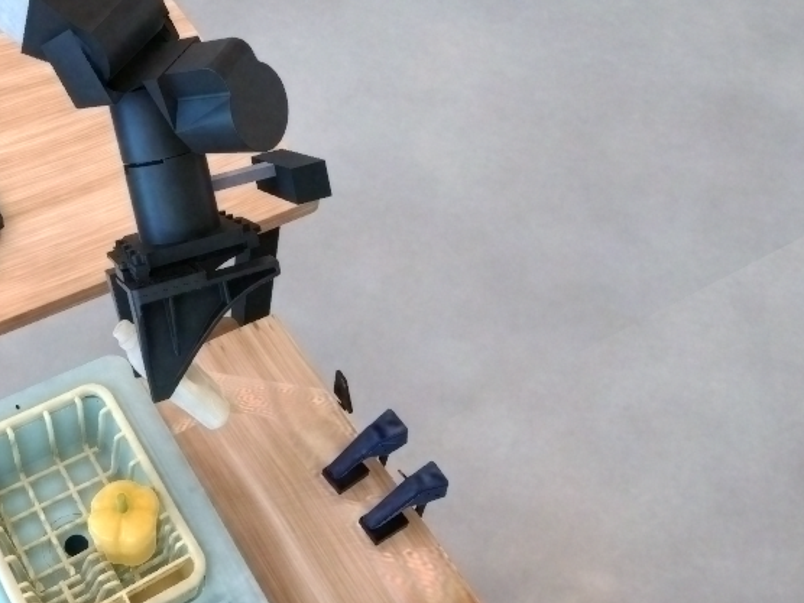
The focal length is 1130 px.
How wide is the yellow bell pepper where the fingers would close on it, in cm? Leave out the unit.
4.7
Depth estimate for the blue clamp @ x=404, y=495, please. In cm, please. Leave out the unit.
88.8
